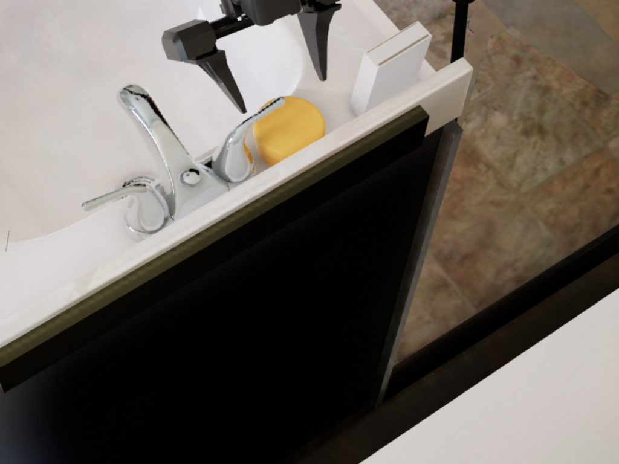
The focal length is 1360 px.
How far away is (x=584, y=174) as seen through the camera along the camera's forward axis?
2.408m

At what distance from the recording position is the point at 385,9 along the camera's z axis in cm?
255.4

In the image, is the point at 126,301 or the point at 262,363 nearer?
the point at 126,301

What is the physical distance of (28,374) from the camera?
1.256 meters

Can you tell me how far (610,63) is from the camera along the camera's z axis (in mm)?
2526

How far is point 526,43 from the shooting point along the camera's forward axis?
2.536m

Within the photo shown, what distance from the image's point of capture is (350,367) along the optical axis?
1.953m

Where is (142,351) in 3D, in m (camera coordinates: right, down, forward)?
(-0.176, 0.125, 1.426)

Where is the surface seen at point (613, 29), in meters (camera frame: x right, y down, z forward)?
(0.574, -0.382, 2.564)

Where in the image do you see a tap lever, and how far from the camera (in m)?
[144,212], 1.301 m

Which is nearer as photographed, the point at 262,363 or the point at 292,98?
the point at 292,98

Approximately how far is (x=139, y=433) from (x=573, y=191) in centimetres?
106.7

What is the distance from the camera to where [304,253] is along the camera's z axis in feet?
4.901

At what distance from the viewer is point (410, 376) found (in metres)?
2.152

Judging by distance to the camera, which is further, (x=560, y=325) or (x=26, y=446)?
(x=560, y=325)

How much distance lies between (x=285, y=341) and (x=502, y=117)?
0.924 meters

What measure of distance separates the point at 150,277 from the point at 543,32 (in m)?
1.480

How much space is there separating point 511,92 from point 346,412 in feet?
2.341
